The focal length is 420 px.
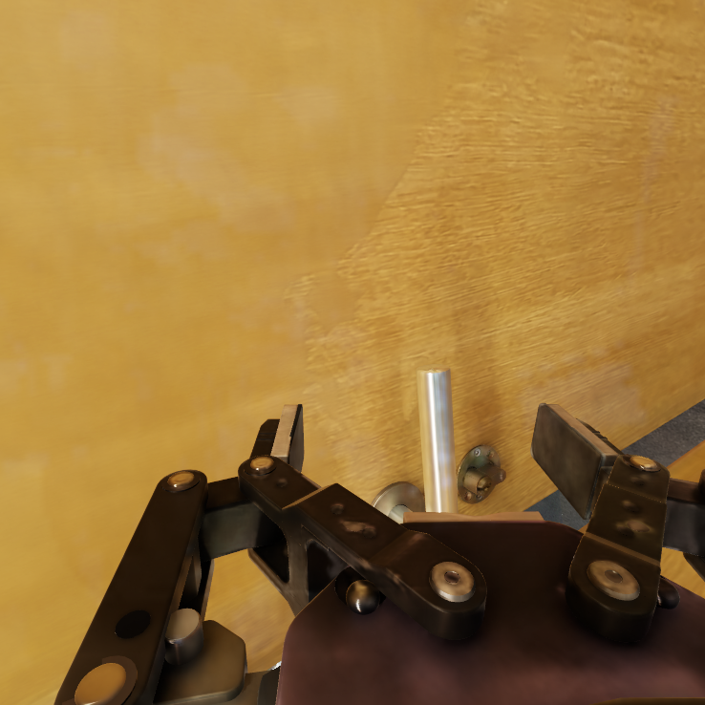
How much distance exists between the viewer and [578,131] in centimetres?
34.4

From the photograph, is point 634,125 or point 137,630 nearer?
point 137,630

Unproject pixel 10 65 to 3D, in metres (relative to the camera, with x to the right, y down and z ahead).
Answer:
(-0.135, -0.113, 0.165)

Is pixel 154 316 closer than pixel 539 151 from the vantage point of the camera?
Yes

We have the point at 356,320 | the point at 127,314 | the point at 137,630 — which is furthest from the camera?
the point at 356,320

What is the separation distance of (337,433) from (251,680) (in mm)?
200

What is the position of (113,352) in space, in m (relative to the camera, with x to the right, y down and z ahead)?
(-0.112, 0.000, 0.197)

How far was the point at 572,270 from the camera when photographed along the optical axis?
36.5cm

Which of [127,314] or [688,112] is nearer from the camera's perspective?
[127,314]

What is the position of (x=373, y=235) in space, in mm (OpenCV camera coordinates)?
(13, -72, 260)

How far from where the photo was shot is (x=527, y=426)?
0.363 meters

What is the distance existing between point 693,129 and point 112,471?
0.588 meters

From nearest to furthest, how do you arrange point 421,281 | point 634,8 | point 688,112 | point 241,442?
point 241,442 → point 421,281 → point 634,8 → point 688,112

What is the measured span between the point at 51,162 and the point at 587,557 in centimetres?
22.6

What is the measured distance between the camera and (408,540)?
7.7cm

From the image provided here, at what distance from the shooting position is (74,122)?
0.584 feet

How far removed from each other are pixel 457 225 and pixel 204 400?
0.657ft

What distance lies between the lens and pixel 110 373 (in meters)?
0.198

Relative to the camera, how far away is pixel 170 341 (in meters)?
0.209

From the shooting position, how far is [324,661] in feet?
0.201

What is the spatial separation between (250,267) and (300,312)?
0.038 meters

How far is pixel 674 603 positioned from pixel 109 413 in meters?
0.213

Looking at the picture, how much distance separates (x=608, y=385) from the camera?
419mm
